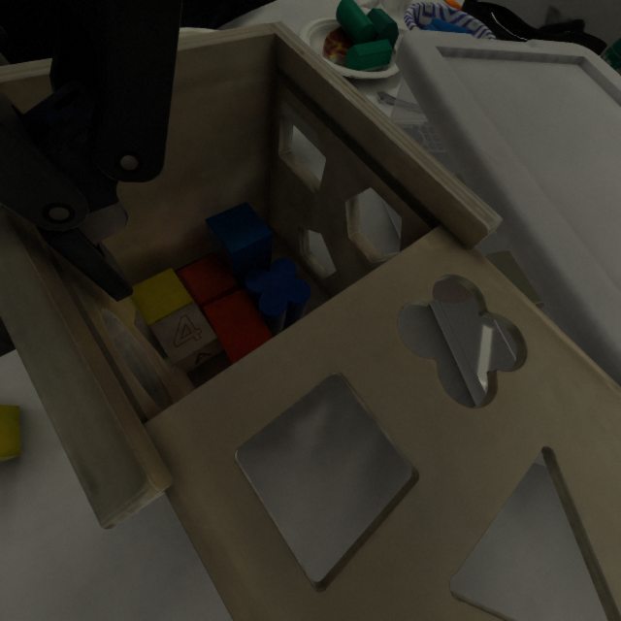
[request] How far from the camera would you say the spot at <171, 308> is, in centimetres? Leave out the unit.
[reply] 16.6
[request] Guess how far the spot at <28, 389> is from the lens. In centimetres, please. Leave out the unit.
[reply] 17.5
[request] Give me the direct distance from the numbered cube @ <189, 341> to the yellow cube @ <169, 295>. In centimetres, please. Leave out the unit.
[reply] 3.3
[request] What is the distance between the blue clover block @ <275, 285> and the spot at <234, 74>, measured point to point, in centimetres? Leave out the unit.
[reply] 10.6
[request] Find the depth of the yellow cube @ <169, 295>. In centimetres, please. Leave out the unit.
[reply] 16.9
